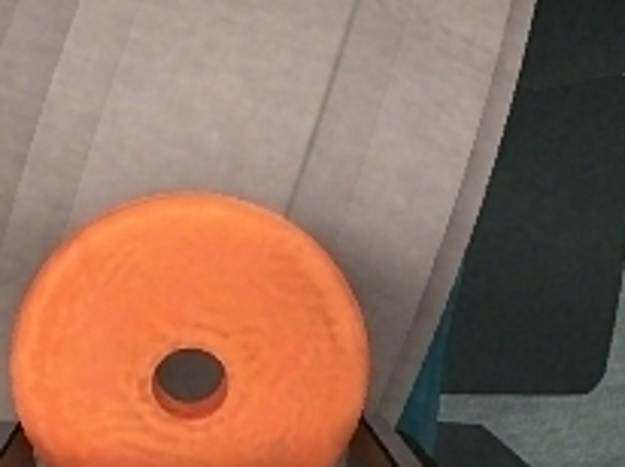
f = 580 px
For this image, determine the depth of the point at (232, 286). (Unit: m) 0.126m
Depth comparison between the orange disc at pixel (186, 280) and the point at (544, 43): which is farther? The point at (544, 43)
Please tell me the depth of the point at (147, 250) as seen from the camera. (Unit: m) 0.121m
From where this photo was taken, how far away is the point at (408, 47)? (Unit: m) 0.180m
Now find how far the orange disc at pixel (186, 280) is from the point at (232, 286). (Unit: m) 0.010m
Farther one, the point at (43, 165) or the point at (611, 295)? The point at (611, 295)
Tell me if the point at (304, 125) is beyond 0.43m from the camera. No
